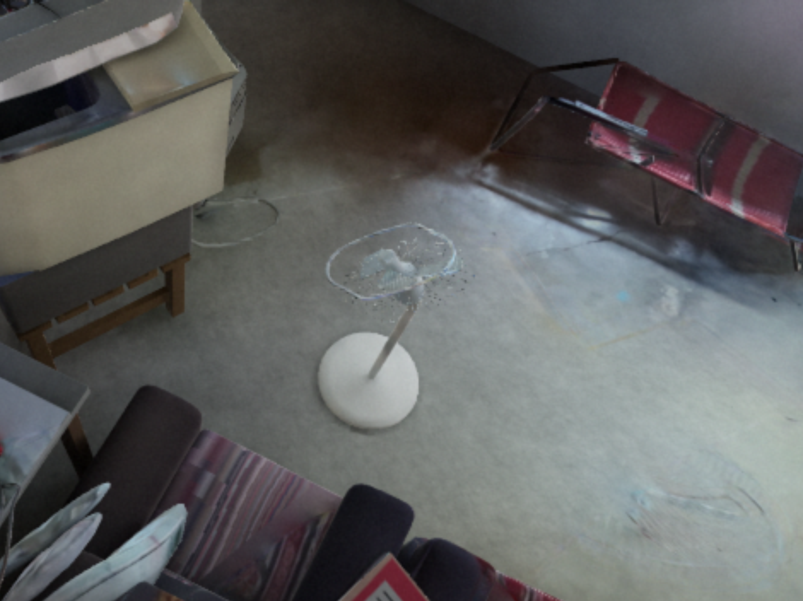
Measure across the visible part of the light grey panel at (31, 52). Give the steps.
Physical span ≈ 17.6 cm
Edge pixels: (16, 10), (45, 88)
Span in the image = √((45 − 16)² + (88 − 10)²) = 83 px
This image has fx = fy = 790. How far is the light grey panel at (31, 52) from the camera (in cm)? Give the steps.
Distance from the camera = focal length × physical span / span in the image = 790 × 17.6 / 83 = 167.5 cm
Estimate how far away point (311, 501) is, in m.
2.262
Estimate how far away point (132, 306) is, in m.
2.629
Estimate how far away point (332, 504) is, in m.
2.276
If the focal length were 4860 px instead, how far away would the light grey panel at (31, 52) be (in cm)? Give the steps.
Distance from the camera = focal length × physical span / span in the image = 4860 × 17.6 / 83 = 1030.6 cm
